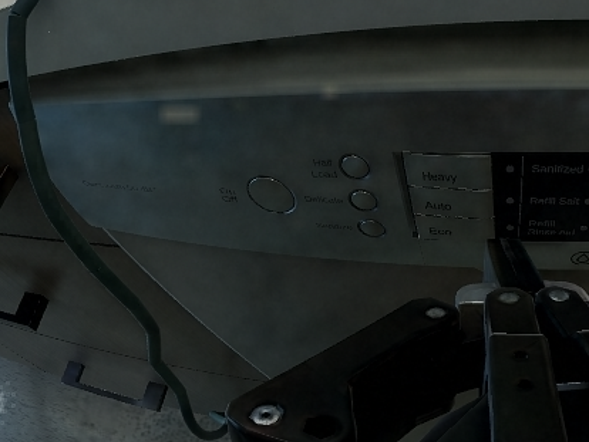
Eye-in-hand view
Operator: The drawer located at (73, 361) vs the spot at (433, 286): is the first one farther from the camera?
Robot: Yes
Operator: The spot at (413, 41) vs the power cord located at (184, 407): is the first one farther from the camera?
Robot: No
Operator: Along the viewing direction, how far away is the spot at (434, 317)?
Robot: Around 114 millimeters.
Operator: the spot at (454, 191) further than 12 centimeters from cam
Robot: Yes
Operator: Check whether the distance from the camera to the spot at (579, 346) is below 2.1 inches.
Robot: No
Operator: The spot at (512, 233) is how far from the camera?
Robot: Depth: 194 millimeters.
